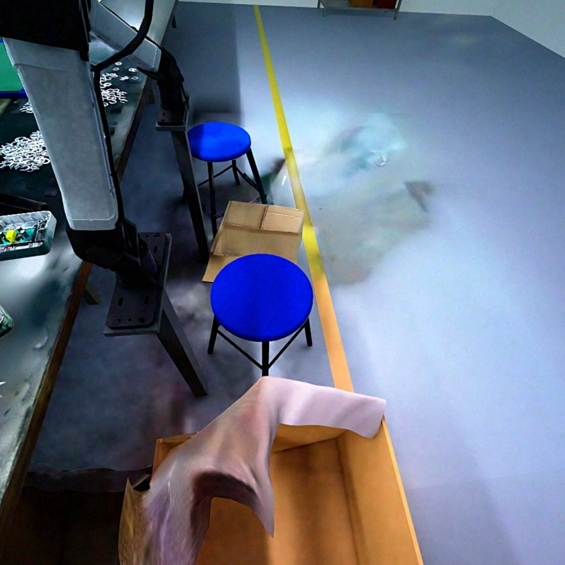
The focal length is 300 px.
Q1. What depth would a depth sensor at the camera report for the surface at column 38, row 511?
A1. about 72.4 centimetres

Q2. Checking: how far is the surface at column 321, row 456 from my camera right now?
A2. about 69.9 centimetres

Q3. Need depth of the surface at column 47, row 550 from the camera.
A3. about 73.9 centimetres

